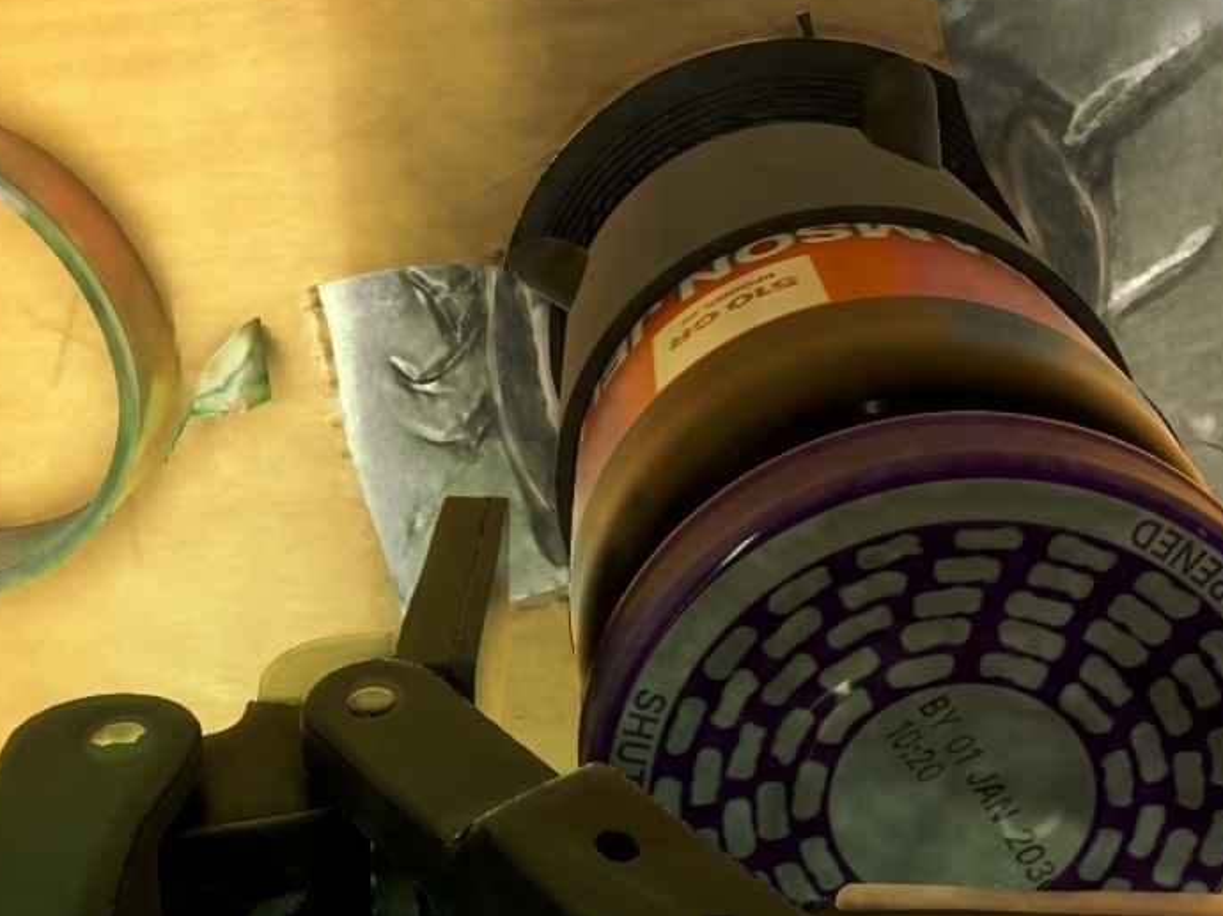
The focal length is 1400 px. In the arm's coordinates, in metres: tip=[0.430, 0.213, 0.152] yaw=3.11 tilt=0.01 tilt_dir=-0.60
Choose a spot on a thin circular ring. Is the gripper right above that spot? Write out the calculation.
Thin circular ring: pixel (75, 208)
Spot straight below the gripper: (794, 346)
Gap right in the image ~ -0.122 m
Gap up in the image ~ 0.022 m
Image right, in the arm's axes = (cos(yaw), sin(yaw)) = (cos(3.11), sin(3.11)) = (-1.000, 0.032)
Image up, in the arm's axes = (-sin(yaw), cos(yaw)) = (-0.032, -1.000)
Move = gap right * image right + gap up * image up = -0.122 * (-1.000, 0.032) + 0.022 * (-0.032, -1.000) = (0.121, -0.026) m
New position = tip + move = (0.430, 0.213) + (0.121, -0.026) = (0.551, 0.187) m
Length of the move = sqrt(0.121**2 + (-0.026)**2) = 0.124 m
Lined up (within 0.02 m)? 0.124 >= 0.02, so no
